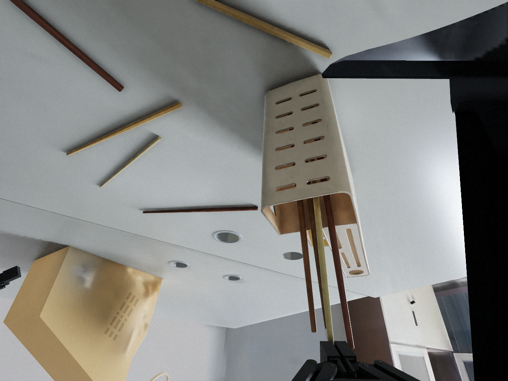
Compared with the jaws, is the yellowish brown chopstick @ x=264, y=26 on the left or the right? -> Left.
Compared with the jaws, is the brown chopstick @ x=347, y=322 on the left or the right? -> Right.
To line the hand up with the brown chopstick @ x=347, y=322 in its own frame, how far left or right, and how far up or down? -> Right: 0.018 meters; up: 0.011 meters.
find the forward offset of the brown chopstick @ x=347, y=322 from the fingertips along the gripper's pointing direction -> 0.022 meters.
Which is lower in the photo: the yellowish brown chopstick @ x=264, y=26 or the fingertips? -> The fingertips.
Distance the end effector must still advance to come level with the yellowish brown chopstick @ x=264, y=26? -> 0.046 meters.
